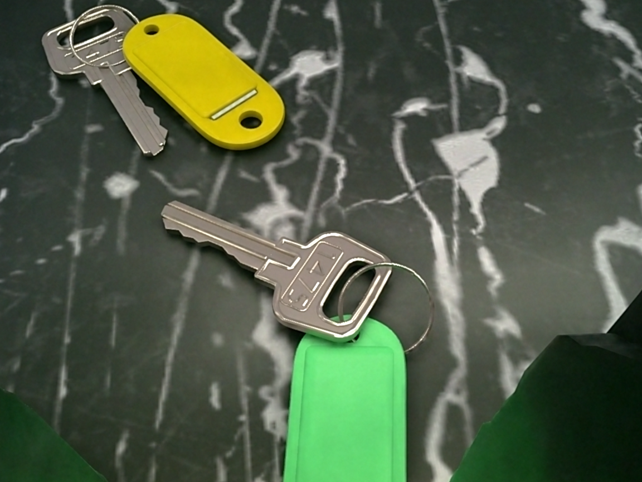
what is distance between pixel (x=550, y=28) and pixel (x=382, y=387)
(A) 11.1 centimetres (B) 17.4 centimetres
(A)
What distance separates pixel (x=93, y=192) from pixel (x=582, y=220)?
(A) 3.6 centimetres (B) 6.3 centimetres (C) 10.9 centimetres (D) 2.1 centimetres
(C)
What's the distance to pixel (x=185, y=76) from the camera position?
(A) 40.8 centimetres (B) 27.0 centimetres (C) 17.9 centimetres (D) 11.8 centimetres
(C)
